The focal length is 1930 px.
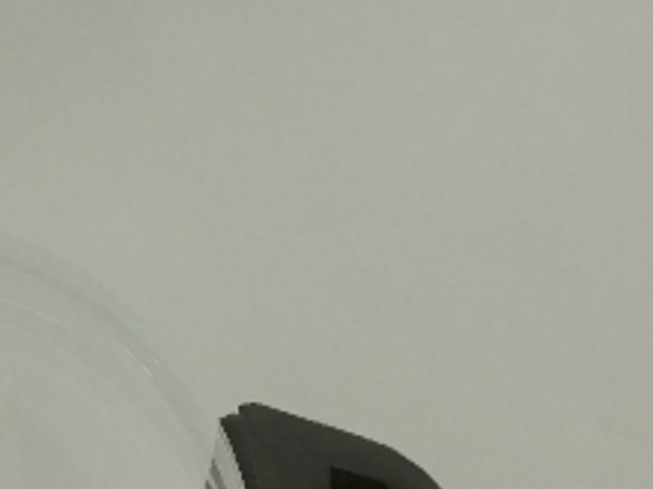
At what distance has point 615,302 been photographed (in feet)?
0.74

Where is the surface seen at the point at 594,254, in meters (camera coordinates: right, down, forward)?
(0.031, 0.001, 0.228)

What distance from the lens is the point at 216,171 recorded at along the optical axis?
22.7 centimetres

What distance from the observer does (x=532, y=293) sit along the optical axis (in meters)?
0.23

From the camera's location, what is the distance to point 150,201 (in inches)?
8.82

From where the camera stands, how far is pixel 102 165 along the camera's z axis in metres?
0.23

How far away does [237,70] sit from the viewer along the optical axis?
23.3 cm

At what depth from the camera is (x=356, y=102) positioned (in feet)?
0.76

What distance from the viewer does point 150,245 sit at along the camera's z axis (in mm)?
222

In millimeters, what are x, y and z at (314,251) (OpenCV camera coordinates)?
(-1, 1, 224)

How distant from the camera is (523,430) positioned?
21.7cm

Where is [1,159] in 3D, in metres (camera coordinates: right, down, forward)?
(-0.038, -0.010, 0.224)
